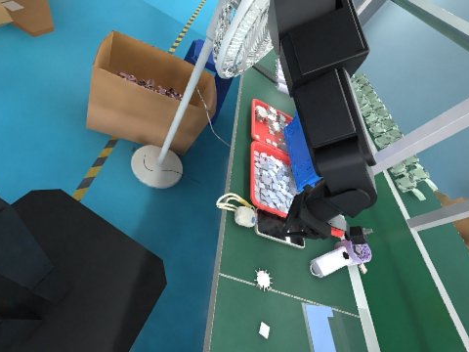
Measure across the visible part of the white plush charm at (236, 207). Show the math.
Actual span: about 10.1 cm
Edge pixels: (221, 195), (254, 222)
Apparent span = sqrt((254 - 221)^2 + (222 - 195)^2) = 43 px
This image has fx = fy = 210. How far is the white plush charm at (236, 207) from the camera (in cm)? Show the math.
Depth = focal length * actual span / apparent span = 210 * 10.1 / 43 = 49.3 cm
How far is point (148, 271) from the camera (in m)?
0.78
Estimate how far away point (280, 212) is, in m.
0.55
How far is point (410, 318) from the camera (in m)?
0.59
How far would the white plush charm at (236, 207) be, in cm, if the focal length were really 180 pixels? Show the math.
Depth = focal length * actual span / apparent span = 180 * 10.1 / 43 = 42.3 cm
